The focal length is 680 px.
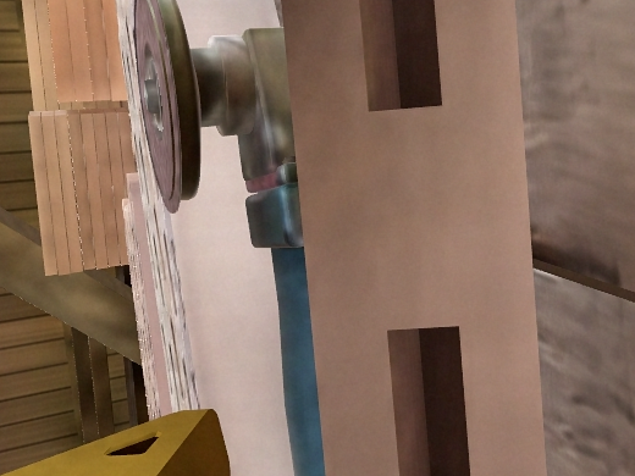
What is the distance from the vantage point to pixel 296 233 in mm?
226

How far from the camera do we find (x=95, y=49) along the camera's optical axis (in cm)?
139.7

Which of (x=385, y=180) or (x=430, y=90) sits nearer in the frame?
(x=385, y=180)

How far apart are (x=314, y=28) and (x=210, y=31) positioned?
349 mm

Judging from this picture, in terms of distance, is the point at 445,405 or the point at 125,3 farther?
the point at 125,3

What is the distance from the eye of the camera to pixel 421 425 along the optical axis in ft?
0.35

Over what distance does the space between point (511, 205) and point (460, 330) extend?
0.01m

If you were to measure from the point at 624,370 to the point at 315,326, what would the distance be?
130 millimetres

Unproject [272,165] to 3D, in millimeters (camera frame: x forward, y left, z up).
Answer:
(232, 14, 25)

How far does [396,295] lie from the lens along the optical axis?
69 mm

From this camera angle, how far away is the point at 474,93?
6.5 centimetres

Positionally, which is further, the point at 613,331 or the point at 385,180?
the point at 613,331

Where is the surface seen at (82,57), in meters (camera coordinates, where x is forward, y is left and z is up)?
(1.380, 0.458, 0.359)

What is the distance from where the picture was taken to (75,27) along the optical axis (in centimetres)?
136.6

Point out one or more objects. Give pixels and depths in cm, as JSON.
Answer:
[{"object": "stacked tiles", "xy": [103, 197], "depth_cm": 144.2}]

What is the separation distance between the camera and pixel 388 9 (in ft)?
0.33

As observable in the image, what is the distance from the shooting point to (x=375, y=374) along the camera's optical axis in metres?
0.07

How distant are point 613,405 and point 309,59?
14.9 centimetres
